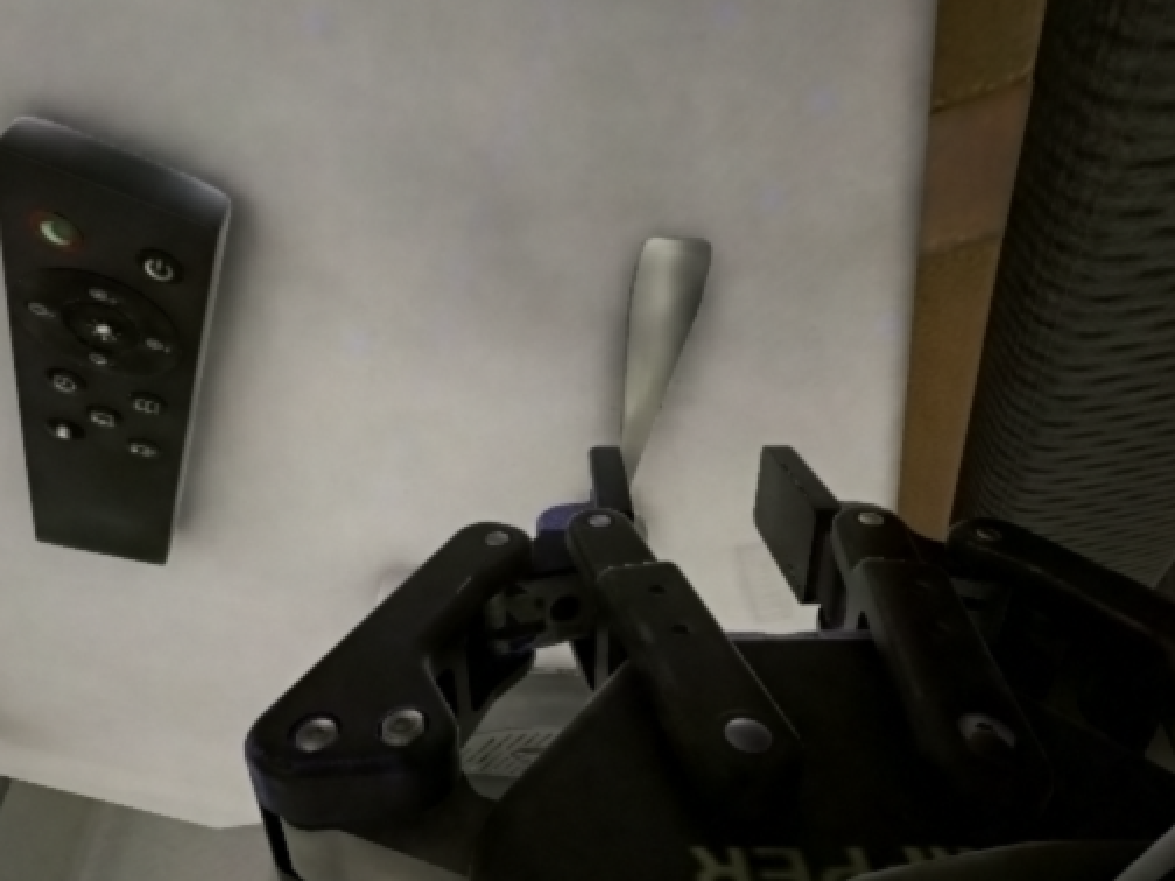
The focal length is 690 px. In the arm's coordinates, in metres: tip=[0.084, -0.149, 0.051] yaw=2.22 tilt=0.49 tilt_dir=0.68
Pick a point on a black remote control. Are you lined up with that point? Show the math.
Black remote control: pixel (117, 448)
Going straight down, the gripper lands at: (667, 365)
Gap right in the image ~ -0.154 m
Gap up in the image ~ -0.013 m
Image right, in the arm's axes = (cos(yaw), sin(yaw)) = (cos(2.22), sin(2.22)) = (-0.605, 0.797)
Image up, in the arm's axes = (-sin(yaw), cos(yaw)) = (-0.797, -0.605)
Move = gap right * image right + gap up * image up = -0.154 * (-0.605, 0.797) + (-0.013) * (-0.797, -0.605) = (0.104, -0.115) m
Target = tip + move = (0.084, -0.149) + (0.104, -0.115) = (0.188, -0.264) m
Distance to move = sqrt(0.104**2 + (-0.115)**2) = 0.155 m
Lined up (within 0.02 m)? 0.155 >= 0.02, so no
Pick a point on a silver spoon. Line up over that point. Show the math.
Silver spoon: pixel (663, 290)
Going straight down, the gripper lands at: (667, 365)
Gap right in the image ~ -0.005 m
Gap up in the image ~ 0.029 m
Image right, in the arm's axes = (cos(yaw), sin(yaw)) = (cos(2.22), sin(2.22)) = (-0.605, 0.797)
Image up, in the arm's axes = (-sin(yaw), cos(yaw)) = (-0.797, -0.605)
Move = gap right * image right + gap up * image up = -0.005 * (-0.605, 0.797) + 0.029 * (-0.797, -0.605) = (-0.020, -0.022) m
Target = tip + move = (0.084, -0.149) + (-0.020, -0.022) = (0.064, -0.171) m
Distance to move = sqrt((-0.020)**2 + (-0.022)**2) = 0.030 m
Lined up before moving (within 0.02 m)? 0.030 >= 0.02, so no
